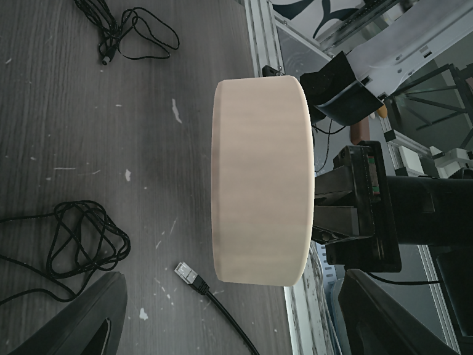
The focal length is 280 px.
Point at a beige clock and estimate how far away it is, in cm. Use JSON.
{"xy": [282, 183], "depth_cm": 10.5}
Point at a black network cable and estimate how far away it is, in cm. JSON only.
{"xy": [202, 289], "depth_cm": 29.1}
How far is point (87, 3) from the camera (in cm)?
31.1
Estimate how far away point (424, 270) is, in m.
0.708
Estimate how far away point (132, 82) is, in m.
0.328
